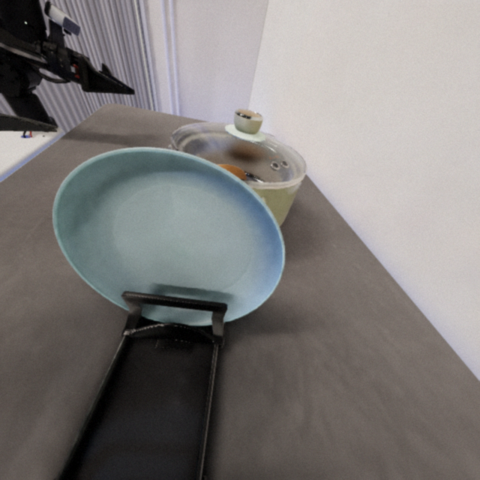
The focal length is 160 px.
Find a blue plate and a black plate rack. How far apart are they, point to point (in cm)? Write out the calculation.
Blue plate: at (233, 235), depth ≈ 16.0 cm
Black plate rack: at (157, 409), depth ≈ 15.6 cm
Difference in the image plane ≈ 18.4 cm
Depth difference = 16.0 - 15.6 = 0.4 cm
Straight-line distance = sqrt(difference in the image plane^2 + depth difference^2) = sqrt(18.4^2 + 0.4^2) = 18.4 cm
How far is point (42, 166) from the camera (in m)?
0.357
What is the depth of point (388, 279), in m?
0.343
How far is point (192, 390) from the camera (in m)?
0.169
